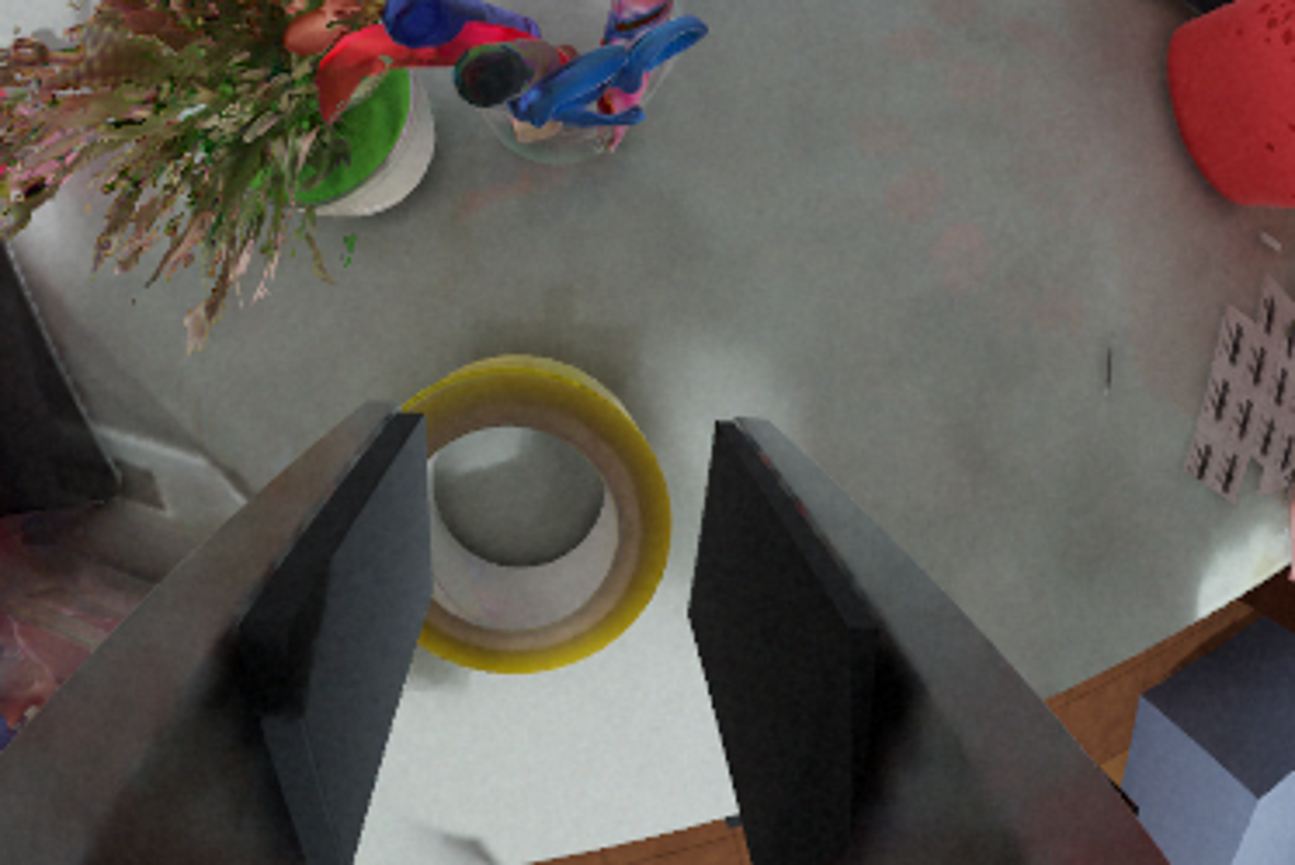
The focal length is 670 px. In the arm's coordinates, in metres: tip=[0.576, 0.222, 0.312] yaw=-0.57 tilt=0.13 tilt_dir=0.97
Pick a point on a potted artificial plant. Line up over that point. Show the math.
Potted artificial plant: pixel (154, 74)
Going straight down, the gripper lands at: (559, 360)
Error right in the picture ≈ -0.099 m
Error up in the picture ≈ 0.083 m
Picture right, in the arm's axes = (cos(yaw), sin(yaw)) = (cos(-0.57), sin(-0.57)) = (0.842, -0.540)
Picture up, in the arm's axes = (-sin(yaw), cos(yaw)) = (0.540, 0.842)
Move = error right · picture right + error up · picture up = -0.099 · (0.842, -0.540) + 0.083 · (0.540, 0.842) = (-0.039, 0.123) m
New position = tip + move = (0.576, 0.222) + (-0.039, 0.123) = (0.537, 0.345) m
Distance to move = √((-0.039)² + 0.123²) = 0.129 m
Already lined up (within 0.02 m)? 0.129 ≥ 0.02, so no
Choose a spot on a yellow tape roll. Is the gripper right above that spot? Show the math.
Yellow tape roll: pixel (532, 630)
Going straight down, the gripper lands at: (559, 360)
Error right in the picture ≈ -0.006 m
Error up in the picture ≈ -0.095 m
Picture right, in the arm's axes = (cos(yaw), sin(yaw)) = (cos(-0.57), sin(-0.57)) = (0.842, -0.540)
Picture up, in the arm's axes = (-sin(yaw), cos(yaw)) = (0.540, 0.842)
Move = error right · picture right + error up · picture up = -0.006 · (0.842, -0.540) + (-0.095) · (0.540, 0.842) = (-0.056, -0.077) m
New position = tip + move = (0.576, 0.222) + (-0.056, -0.077) = (0.520, 0.145) m
Distance to move = √((-0.056)² + (-0.077)²) = 0.095 m
Lined up (within 0.02 m)? 0.095 ≥ 0.02, so no
